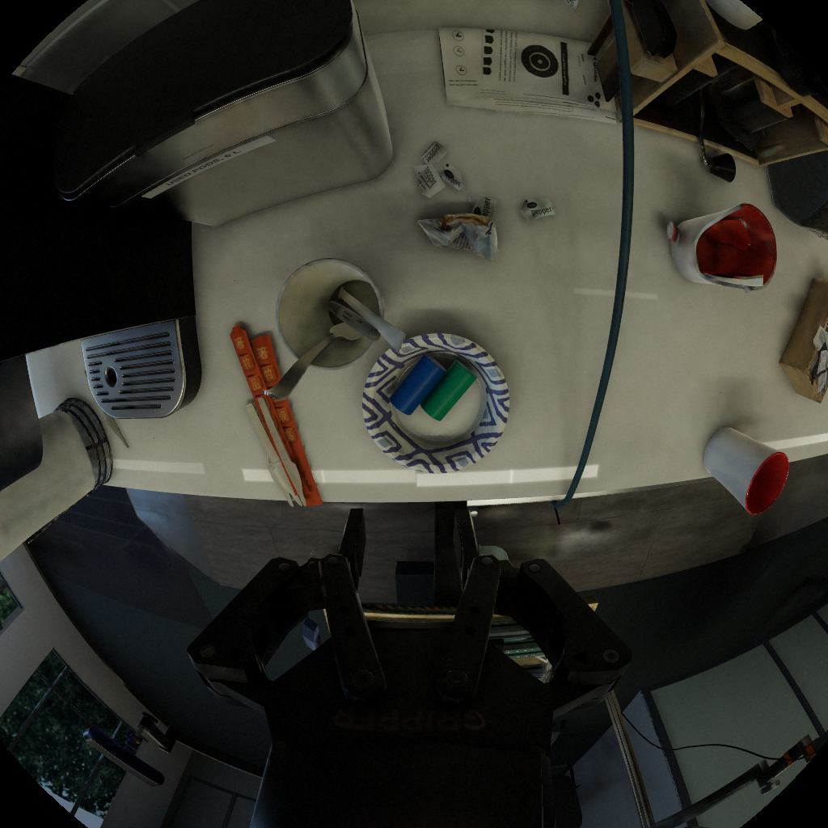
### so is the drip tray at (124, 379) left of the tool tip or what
yes

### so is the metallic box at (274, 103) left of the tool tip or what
yes

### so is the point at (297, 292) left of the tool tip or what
yes

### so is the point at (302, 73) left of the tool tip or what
yes

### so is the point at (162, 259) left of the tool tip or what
yes

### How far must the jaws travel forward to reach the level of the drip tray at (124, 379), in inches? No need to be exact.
about 8 in

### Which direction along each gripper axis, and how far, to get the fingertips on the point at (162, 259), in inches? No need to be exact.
left by 11 in, then up by 7 in, then forward by 7 in

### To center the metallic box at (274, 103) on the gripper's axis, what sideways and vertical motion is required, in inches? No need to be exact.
left by 3 in, then up by 9 in

